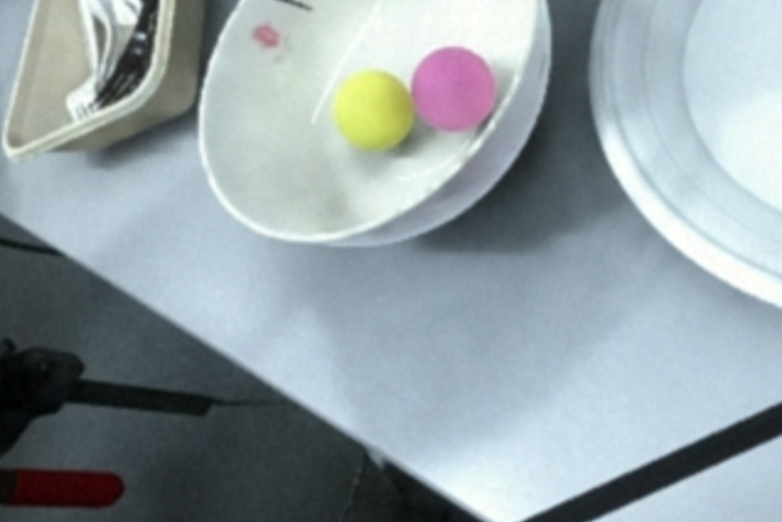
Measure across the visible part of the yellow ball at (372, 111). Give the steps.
Physical span ≈ 3.8 cm
Edge pixels: (372, 69), (372, 149)
Apparent span = 149 - 69 = 80 px
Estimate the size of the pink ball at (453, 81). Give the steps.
Physical span ≈ 3.9 cm
Edge pixels: (453, 46), (453, 132)
Apparent span = 132 - 46 = 86 px
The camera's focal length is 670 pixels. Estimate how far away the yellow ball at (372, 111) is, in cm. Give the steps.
Depth = focal length × physical span / apparent span = 670 × 3.8 / 80 = 31.8 cm
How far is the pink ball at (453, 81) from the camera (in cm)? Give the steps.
Depth = focal length × physical span / apparent span = 670 × 3.9 / 86 = 30.4 cm
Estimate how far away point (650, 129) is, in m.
0.268
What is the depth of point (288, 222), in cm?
29.9
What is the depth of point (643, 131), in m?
0.267
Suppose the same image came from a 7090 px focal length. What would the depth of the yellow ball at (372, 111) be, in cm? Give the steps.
Depth = focal length × physical span / apparent span = 7090 × 3.8 / 80 = 336.8 cm
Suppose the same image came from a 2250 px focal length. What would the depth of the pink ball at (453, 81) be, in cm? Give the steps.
Depth = focal length × physical span / apparent span = 2250 × 3.9 / 86 = 102.0 cm
